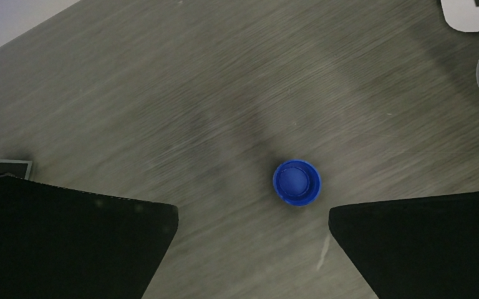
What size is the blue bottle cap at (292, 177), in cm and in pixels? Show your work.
True size: about 3.1 cm
Opposite edges: (280, 165), (314, 199)
Apparent size = sqrt((314 - 280)^2 + (199 - 165)^2) = 48 px
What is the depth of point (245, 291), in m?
0.11
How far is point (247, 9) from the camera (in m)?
0.14
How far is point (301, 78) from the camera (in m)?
0.13
